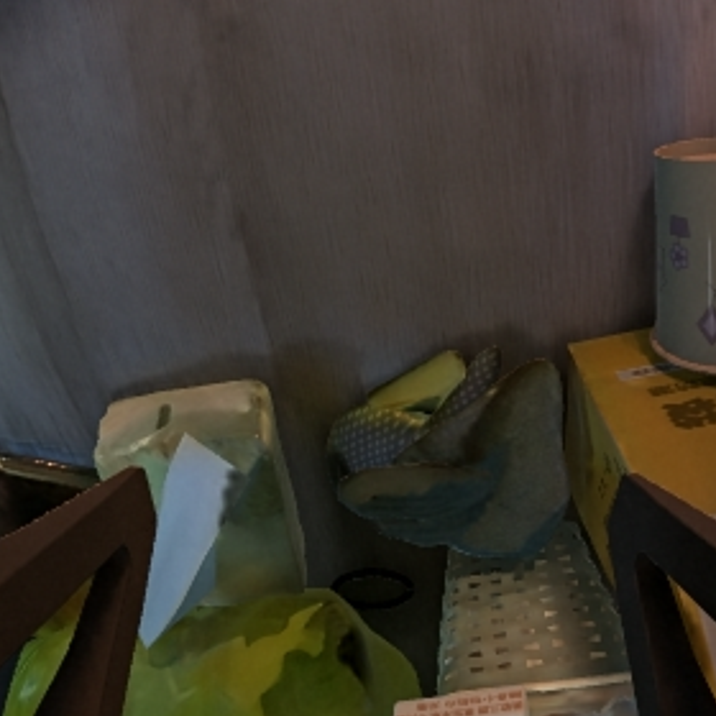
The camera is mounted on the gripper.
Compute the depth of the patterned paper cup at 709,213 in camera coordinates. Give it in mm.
216 mm
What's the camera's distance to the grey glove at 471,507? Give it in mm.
302 mm
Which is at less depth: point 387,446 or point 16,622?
Point 16,622
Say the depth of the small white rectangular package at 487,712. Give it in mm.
261 mm
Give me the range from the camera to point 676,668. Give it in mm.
90 mm
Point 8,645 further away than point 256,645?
No
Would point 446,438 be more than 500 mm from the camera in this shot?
No
